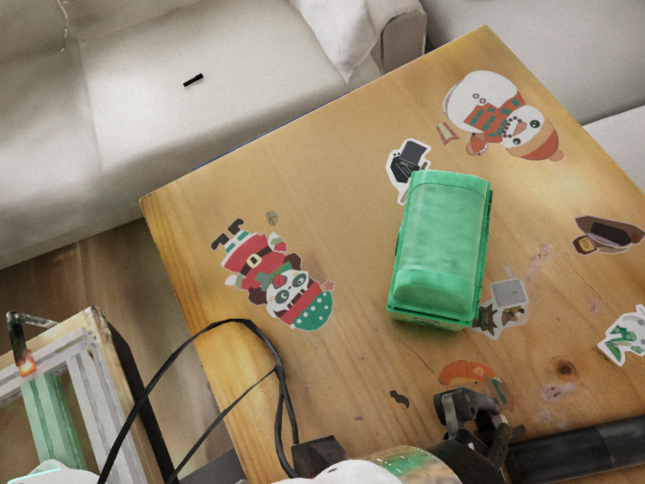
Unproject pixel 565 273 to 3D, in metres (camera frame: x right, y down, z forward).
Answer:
(0.249, 0.032, 0.469)

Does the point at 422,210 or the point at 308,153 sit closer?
the point at 422,210

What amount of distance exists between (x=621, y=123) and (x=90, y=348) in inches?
47.86

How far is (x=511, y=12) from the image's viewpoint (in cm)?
125.4

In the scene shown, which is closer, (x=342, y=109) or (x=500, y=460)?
(x=500, y=460)

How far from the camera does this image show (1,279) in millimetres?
1666

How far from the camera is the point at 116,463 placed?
62.7 cm

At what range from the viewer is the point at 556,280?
468 mm

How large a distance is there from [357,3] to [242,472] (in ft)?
4.343

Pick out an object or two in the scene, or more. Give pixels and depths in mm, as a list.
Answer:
- green treasure chest (453, 269): 384 mm

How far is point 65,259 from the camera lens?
1.660 meters

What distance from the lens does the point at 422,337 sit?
1.526 feet

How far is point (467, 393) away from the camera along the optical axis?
0.344 metres

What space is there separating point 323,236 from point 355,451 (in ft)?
0.734

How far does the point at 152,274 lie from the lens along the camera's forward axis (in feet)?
5.222

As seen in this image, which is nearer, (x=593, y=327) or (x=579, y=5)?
(x=593, y=327)

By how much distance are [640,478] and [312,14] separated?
1.345 metres

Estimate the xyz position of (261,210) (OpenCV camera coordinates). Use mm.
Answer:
(-71, -37, 542)
